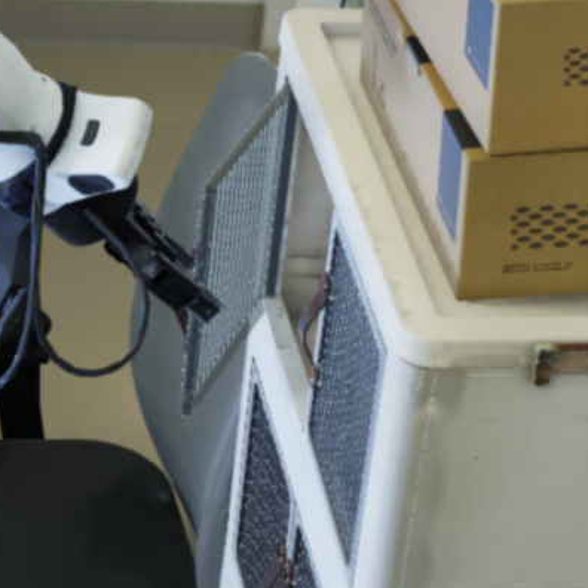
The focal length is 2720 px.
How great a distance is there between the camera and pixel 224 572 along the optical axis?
2.40m

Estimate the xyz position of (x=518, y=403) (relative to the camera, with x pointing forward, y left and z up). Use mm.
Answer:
(1780, -147, -71)

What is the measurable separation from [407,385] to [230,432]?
3.786ft

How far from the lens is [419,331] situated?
68.82 inches

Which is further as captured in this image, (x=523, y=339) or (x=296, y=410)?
(x=296, y=410)

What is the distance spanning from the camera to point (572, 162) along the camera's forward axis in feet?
5.79

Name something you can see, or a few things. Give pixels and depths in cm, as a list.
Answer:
- cardboard box (587, 60): 172.9 cm

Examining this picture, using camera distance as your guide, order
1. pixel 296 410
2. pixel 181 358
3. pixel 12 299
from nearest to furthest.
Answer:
pixel 12 299 < pixel 296 410 < pixel 181 358

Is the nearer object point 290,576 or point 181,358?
point 290,576

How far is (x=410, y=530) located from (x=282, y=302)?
0.43 metres

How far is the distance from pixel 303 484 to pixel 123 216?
273 mm

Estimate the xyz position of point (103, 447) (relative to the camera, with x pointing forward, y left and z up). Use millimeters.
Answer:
(3421, 241, -194)

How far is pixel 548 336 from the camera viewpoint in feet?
5.77

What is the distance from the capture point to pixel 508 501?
1825 millimetres

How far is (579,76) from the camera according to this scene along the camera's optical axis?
1.73 m

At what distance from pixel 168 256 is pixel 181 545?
1352 millimetres

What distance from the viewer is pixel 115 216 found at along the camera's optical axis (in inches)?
75.57

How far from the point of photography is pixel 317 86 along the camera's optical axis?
2019 mm
